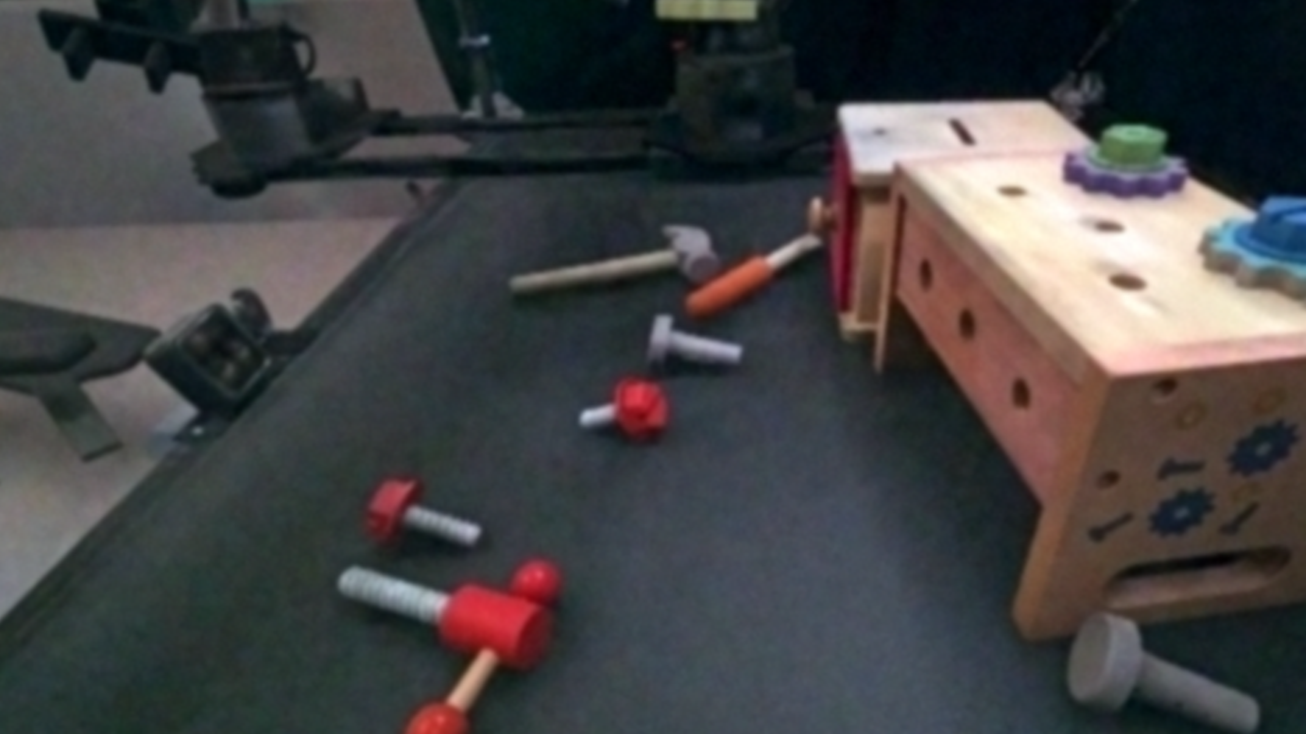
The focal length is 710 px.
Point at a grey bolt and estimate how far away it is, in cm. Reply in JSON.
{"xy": [1100, 660], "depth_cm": 24.5}
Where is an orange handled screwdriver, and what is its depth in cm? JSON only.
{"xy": [704, 302], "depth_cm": 48.5}
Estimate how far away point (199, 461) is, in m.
0.390
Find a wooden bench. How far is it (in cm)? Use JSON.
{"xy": [1061, 311], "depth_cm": 23.8}
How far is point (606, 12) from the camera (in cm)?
85.2
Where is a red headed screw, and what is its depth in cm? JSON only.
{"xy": [400, 498], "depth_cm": 31.4}
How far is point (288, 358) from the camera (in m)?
0.478
